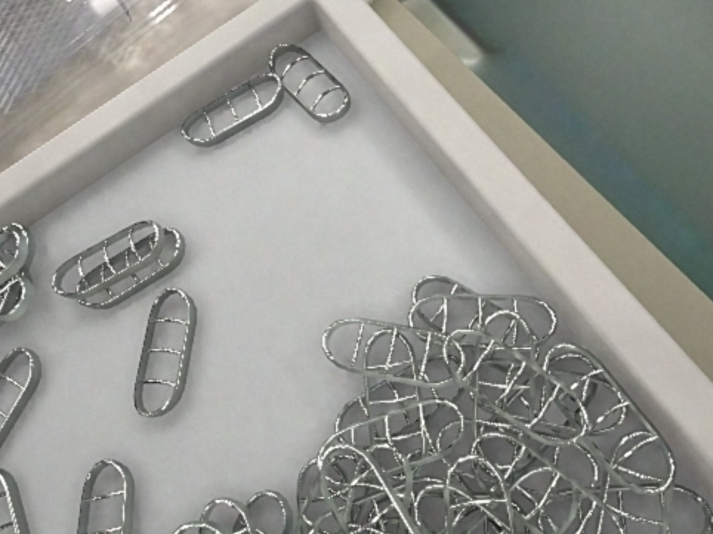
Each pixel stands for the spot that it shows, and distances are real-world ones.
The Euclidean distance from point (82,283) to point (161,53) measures 6.2 inches.
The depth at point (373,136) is 10.0 inches.
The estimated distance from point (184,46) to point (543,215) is 9.7 inches.
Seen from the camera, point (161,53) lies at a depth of 13.4 inches.
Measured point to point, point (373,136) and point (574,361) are 5.2 inches apart.
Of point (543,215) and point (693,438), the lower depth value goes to point (693,438).
